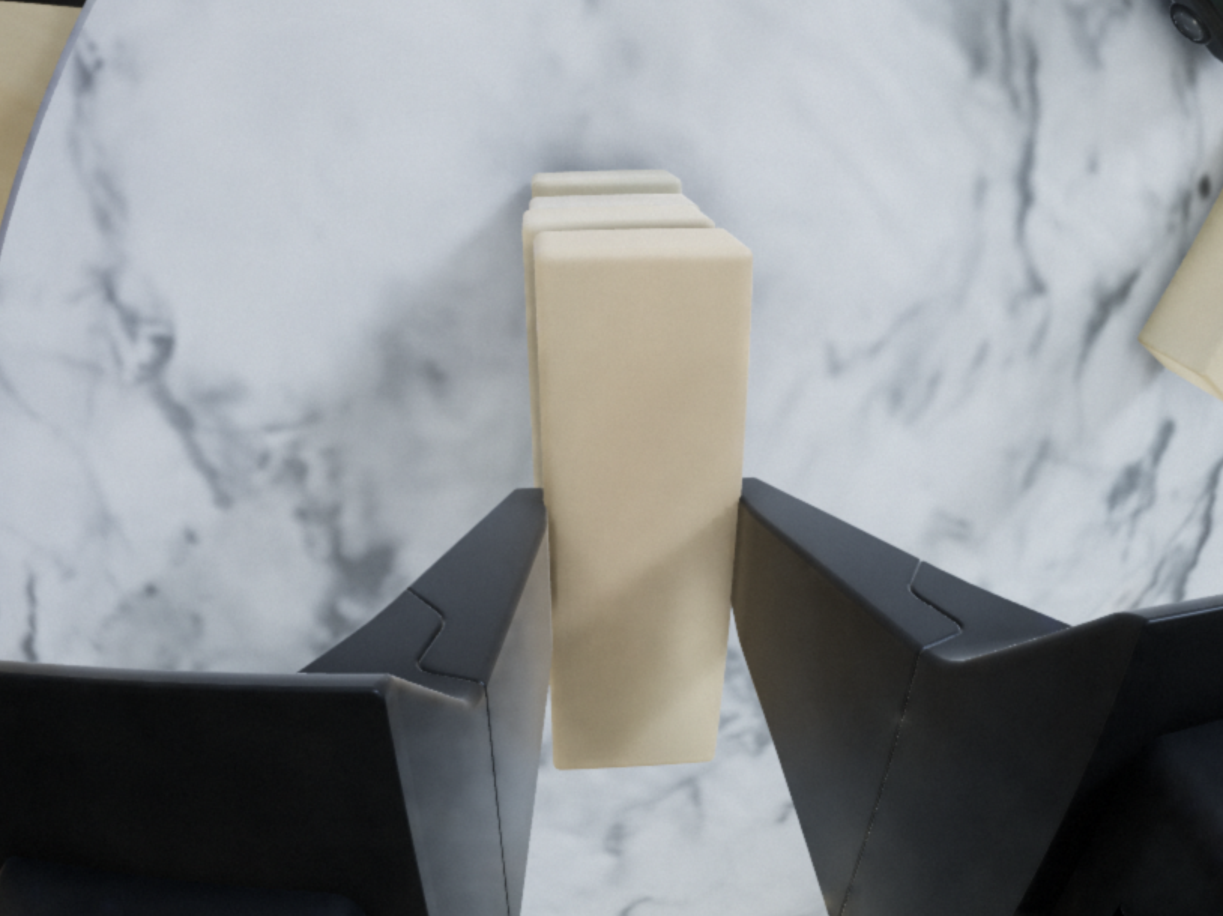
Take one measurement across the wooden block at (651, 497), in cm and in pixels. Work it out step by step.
Actual span ≈ 2.3 cm
Opposite edges: (544, 501), (740, 494)
Span in pixels = √((740 − 544)² + (501 − 494)²) = 196 px
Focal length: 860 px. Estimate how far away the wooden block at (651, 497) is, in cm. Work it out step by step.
Distance = focal length × actual span ÷ span in pixels = 860 × 2.3 ÷ 196 = 10.1 cm
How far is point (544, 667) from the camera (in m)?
0.094
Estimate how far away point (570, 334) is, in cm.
9.2
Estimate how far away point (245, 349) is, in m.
0.161
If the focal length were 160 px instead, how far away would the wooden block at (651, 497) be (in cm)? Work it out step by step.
Distance = focal length × actual span ÷ span in pixels = 160 × 2.3 ÷ 196 = 1.9 cm
